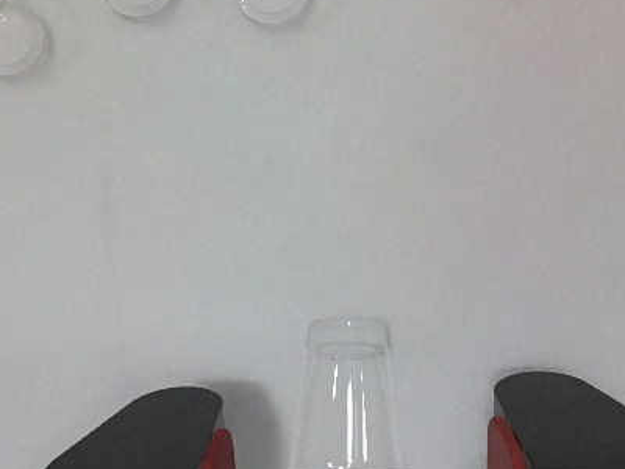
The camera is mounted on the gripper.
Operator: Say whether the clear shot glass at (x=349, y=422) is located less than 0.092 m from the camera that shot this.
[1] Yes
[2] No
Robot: [2] No
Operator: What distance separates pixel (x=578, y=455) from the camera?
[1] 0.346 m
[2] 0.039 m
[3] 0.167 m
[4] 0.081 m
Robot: [3] 0.167 m
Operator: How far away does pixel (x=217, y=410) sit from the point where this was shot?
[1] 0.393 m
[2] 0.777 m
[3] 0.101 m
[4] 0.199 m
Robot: [4] 0.199 m
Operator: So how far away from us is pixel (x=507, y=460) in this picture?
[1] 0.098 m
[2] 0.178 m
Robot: [2] 0.178 m
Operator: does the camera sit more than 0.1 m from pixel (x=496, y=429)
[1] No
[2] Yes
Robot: [2] Yes
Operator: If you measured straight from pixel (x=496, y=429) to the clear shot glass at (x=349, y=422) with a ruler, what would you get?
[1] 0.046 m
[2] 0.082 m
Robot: [1] 0.046 m
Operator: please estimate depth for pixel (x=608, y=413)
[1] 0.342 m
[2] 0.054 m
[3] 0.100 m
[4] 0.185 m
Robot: [4] 0.185 m
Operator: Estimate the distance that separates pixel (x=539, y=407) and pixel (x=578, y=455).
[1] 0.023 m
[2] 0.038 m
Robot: [1] 0.023 m
